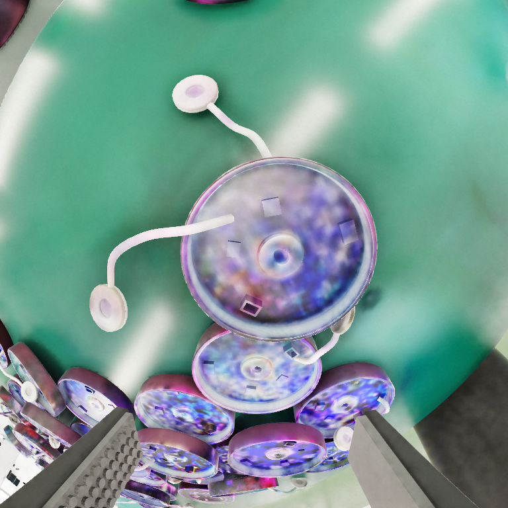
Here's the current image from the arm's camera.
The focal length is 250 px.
1. For the TCP to reach pixel (94, 264), what translation is needed in the TCP frame?
A: right: 7.3 cm, up: 5.8 cm, forward: 2.7 cm B: left: 7.3 cm, down: 5.8 cm, forward: 2.7 cm C: right: 7.3 cm, down: 5.8 cm, forward: 2.7 cm D: left: 7.3 cm, up: 5.8 cm, forward: 2.7 cm
D
2. Determine the lateral and vertical displacement of the end effector required to align it with pixel (220, 489) in the end effector's frame.
A: left: 2.3 cm, up: 12.1 cm B: left: 2.3 cm, down: 12.1 cm C: right: 2.3 cm, up: 12.1 cm D: right: 2.3 cm, down: 12.1 cm
B
3. Tell me how much farther the gripper must advance to line up with pixel (427, 372).
A: 11.8 cm B: 56.7 cm C: 5.4 cm D: 25.8 cm
C
4. How far to go forward till I'm level with pixel (220, 489)?
A: 3.2 cm B: 6.3 cm C: 2.3 cm D: 4.5 cm
B
5. lateral delta fingertips to pixel (427, 372)
A: left: 12.0 cm B: right: 12.0 cm
B
